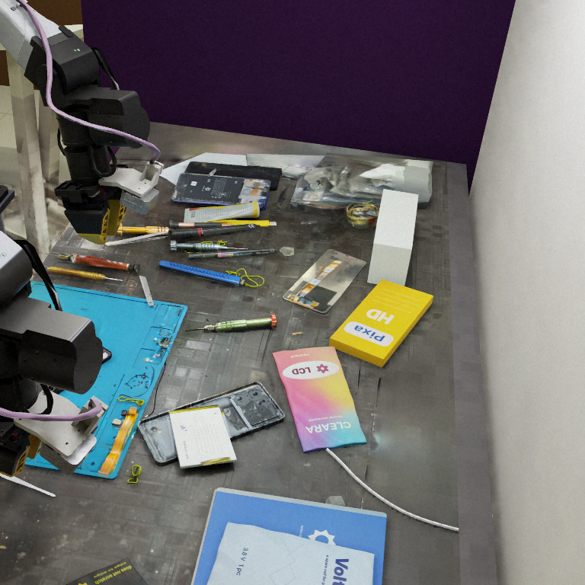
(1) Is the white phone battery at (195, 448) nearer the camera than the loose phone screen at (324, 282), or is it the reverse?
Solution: Going with the white phone battery.
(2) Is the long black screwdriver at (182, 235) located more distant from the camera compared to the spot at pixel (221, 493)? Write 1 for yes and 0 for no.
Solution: 1
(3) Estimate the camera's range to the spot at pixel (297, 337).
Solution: Roughly 118.8 cm.
